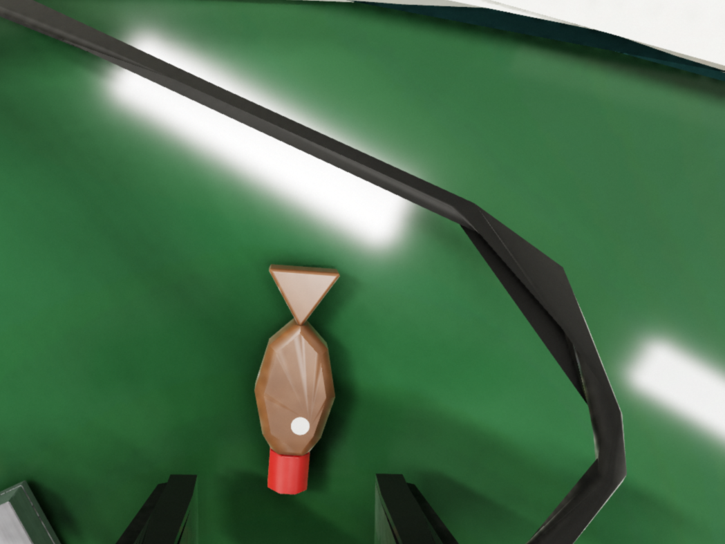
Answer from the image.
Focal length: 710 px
How much up-down offset separates the surface at 303,222 from the TCP's approach line in the tool frame? Answer in millimeters.
Up by 75 mm.
Give the end-effector-frame move to the surface at 250,406, all three parts. Answer in millimeters.
Left by 10 mm, up by 22 mm, forward by 13 mm.
How much should the claw move across and up or down to aim at the surface at 652,373? Answer in millimeters.
Right by 105 mm, up by 32 mm.
How far should the end effector advance along its axis to be level with the surface at 303,222? Answer in millimeters.
About 13 mm.
